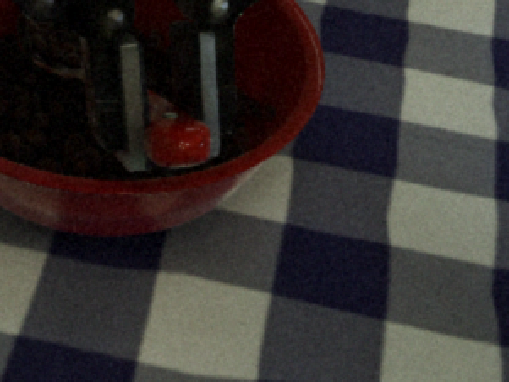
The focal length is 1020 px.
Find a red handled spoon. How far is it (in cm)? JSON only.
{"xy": [178, 136], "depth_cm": 27.4}
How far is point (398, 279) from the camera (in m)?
0.40
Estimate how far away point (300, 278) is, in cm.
39.2
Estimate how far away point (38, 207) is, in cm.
35.8
